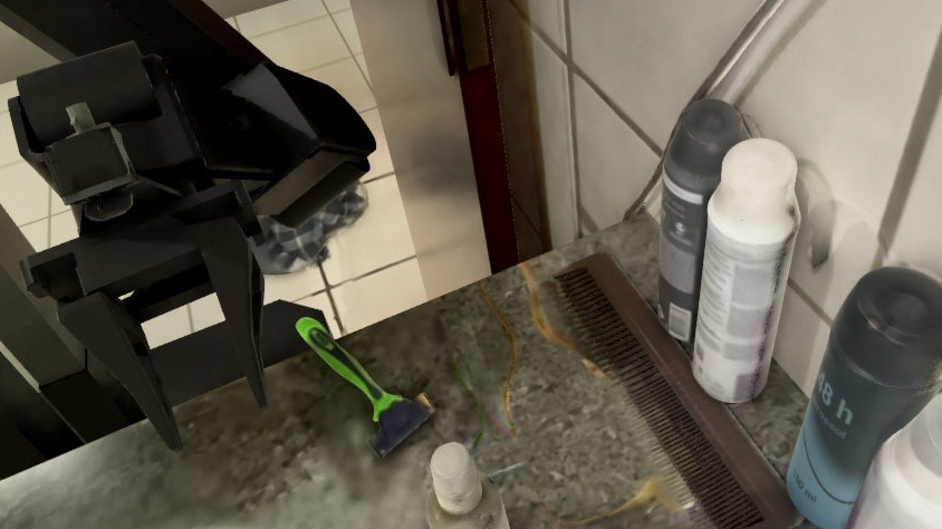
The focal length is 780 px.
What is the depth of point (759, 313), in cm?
38.4
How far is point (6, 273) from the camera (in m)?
0.74
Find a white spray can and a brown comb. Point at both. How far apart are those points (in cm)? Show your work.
White spray can: pixel (743, 299), depth ≈ 37.8 cm
Brown comb: pixel (603, 271), depth ≈ 51.7 cm
Difference in the image plane ≈ 5.2 cm
Depth difference = 51.7 − 37.8 = 13.9 cm
Distance = √(difference in the image plane² + depth difference²) = √(5.2² + 13.9²) = 14.8 cm
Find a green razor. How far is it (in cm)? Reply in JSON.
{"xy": [392, 425], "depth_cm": 43.7}
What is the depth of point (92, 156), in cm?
29.9
